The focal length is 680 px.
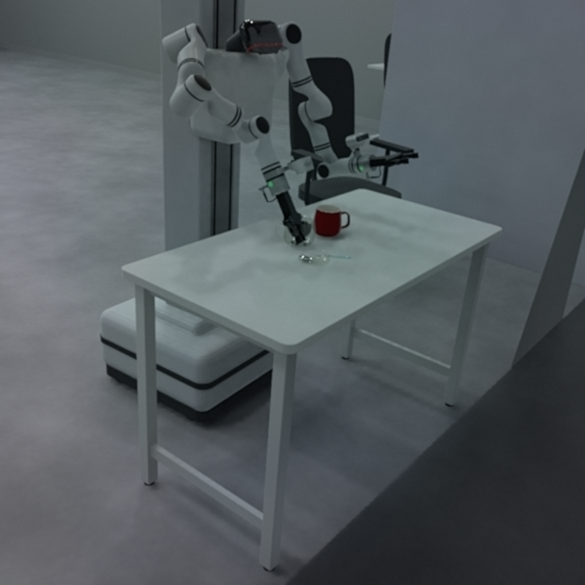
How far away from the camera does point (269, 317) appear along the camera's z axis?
1.620 m

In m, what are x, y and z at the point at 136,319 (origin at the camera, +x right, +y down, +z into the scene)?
(-0.435, 0.076, 1.890)

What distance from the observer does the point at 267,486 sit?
1.740 meters

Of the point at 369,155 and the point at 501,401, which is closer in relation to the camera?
the point at 369,155

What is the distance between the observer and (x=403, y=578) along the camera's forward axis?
186.9 cm

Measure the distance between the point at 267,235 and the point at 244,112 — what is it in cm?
38.2

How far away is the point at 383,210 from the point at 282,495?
1.131 m

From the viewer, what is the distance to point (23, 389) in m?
2.554

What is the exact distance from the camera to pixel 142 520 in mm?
1996

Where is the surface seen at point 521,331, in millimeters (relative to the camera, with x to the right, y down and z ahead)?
(1114, 188, 3293)

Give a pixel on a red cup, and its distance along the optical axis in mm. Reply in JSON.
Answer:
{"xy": [329, 225], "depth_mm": 2119}

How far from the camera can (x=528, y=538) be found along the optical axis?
2.040m

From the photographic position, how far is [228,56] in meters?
1.997

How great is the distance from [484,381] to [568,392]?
0.344 m

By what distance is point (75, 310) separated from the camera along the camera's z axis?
315.7cm

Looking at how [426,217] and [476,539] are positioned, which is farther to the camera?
[426,217]

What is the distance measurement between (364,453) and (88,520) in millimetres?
933

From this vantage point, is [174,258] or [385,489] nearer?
[174,258]

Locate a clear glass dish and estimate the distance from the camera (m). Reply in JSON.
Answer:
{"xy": [304, 258], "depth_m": 1.931}
